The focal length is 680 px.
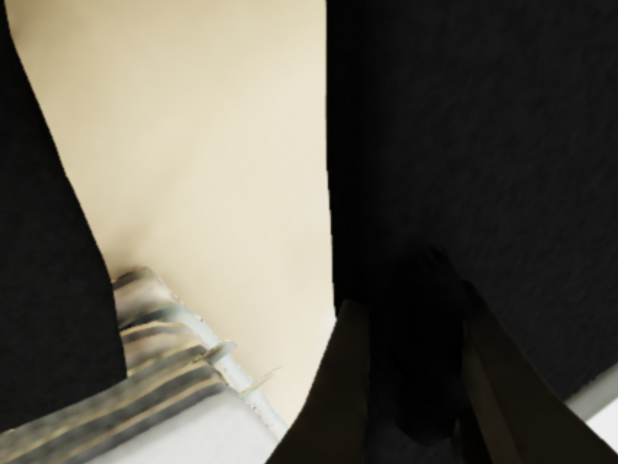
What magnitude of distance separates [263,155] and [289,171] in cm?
1.9

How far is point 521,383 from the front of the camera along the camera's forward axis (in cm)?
8.2

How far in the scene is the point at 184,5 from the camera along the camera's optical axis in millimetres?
235

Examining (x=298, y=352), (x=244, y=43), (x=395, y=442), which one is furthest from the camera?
(x=298, y=352)

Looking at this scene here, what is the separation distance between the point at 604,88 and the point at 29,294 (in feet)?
0.413

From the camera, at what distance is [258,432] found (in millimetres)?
249

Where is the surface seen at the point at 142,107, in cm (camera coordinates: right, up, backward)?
(-6.0, 4.5, -24.9)

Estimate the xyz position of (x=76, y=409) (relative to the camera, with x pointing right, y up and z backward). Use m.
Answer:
(-0.083, -0.064, -0.253)

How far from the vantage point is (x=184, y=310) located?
293 mm

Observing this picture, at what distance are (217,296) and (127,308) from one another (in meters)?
0.056

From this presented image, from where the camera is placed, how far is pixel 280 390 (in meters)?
0.412

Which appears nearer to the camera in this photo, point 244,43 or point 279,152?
point 244,43

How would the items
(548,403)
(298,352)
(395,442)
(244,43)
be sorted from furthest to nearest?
(298,352) > (244,43) > (395,442) > (548,403)

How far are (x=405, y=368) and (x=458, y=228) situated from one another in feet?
0.079

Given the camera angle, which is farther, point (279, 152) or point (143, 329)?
point (279, 152)

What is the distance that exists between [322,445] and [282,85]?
218mm

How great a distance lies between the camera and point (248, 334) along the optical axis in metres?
0.362

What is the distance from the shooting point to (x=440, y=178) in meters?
0.095

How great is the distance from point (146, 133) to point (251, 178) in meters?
0.056

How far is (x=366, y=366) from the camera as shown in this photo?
9.1 centimetres

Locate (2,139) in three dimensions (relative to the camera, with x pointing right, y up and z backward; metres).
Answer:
(-0.059, 0.018, -0.136)

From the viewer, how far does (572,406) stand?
70.2 cm

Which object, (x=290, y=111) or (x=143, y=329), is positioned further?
(x=290, y=111)
